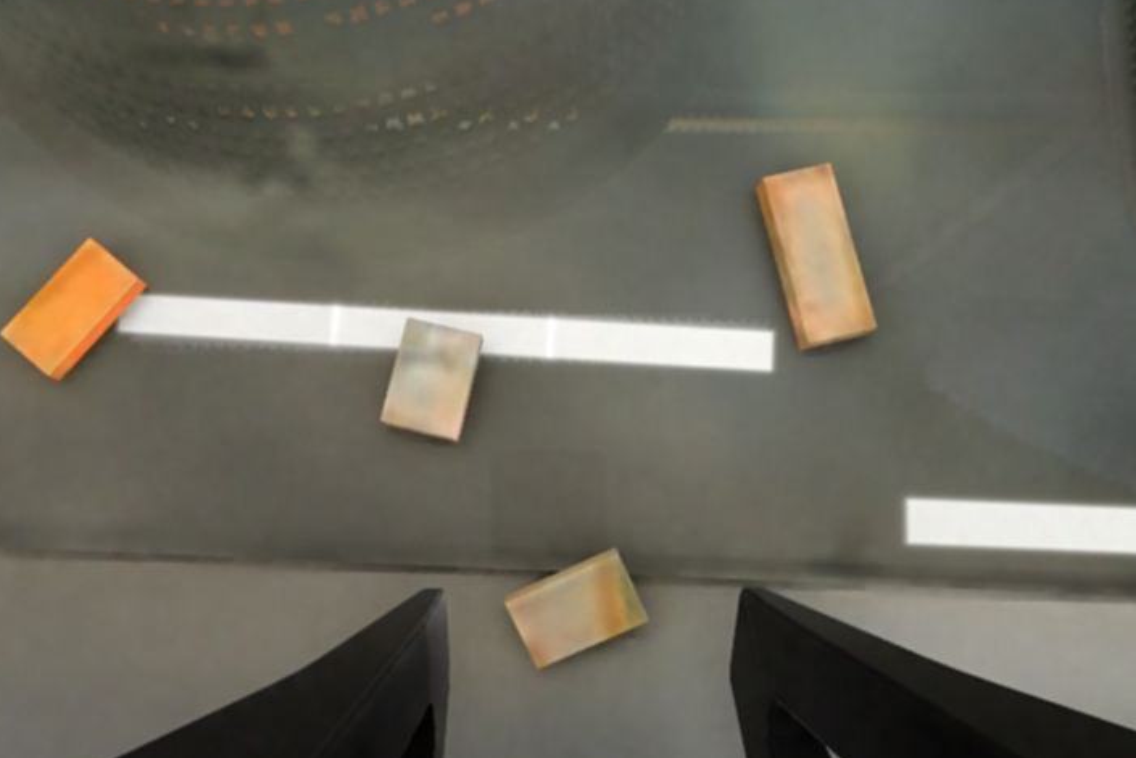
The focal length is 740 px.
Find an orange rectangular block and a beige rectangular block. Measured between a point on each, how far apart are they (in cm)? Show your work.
Orange rectangular block: pixel (79, 304), depth ≈ 11.9 cm
Beige rectangular block: pixel (574, 616), depth ≈ 11.6 cm
Offset across the image ≈ 9.4 cm
Depth offset = 11.9 − 11.6 = 0.3 cm
Distance = √(offset across the image² + depth offset²) = √(9.4² + 0.3²) = 9.4 cm
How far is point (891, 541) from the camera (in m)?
0.119
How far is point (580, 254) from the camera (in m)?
0.124
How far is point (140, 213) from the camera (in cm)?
12.4
